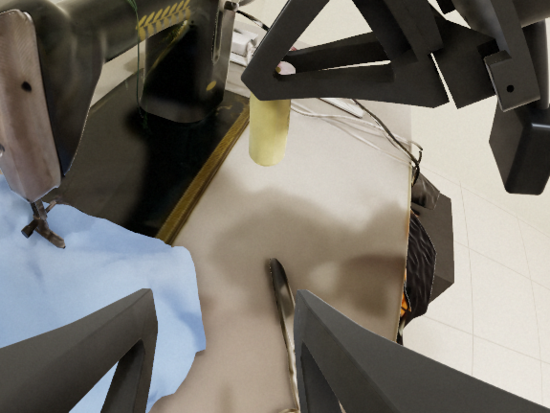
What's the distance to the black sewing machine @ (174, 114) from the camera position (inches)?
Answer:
It's about 15.2 inches away.
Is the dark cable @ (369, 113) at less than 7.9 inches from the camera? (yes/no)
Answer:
No
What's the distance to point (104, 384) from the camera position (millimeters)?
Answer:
Maybe 186 millimeters.
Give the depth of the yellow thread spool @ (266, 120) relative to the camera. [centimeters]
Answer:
It's roughly 16.1 centimeters from the lens.
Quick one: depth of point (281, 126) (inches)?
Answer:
Close to 6.5 inches.
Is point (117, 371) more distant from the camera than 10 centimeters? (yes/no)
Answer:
No
